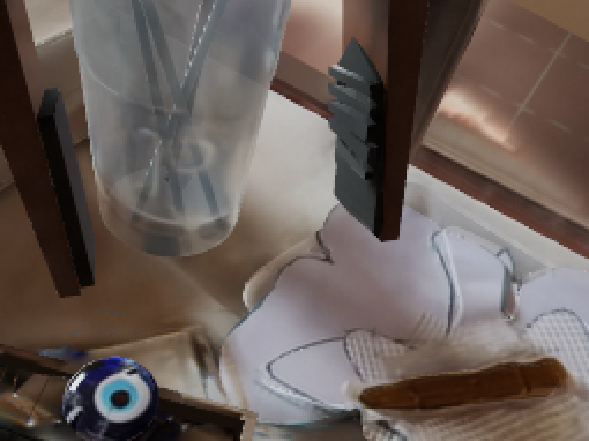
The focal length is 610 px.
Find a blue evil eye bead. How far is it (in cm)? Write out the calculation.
Location: (130, 393)
Edge pixels: (77, 433), (144, 367)
Apparent size = √((144 − 77)² + (433 − 367)²) = 94 px
True size ≈ 4.0 cm
Depth = focal length × true size ÷ apparent size = 610 × 4.0 ÷ 94 = 26.0 cm
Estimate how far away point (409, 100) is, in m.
0.13
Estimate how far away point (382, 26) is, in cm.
12.0
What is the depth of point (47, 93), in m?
0.13
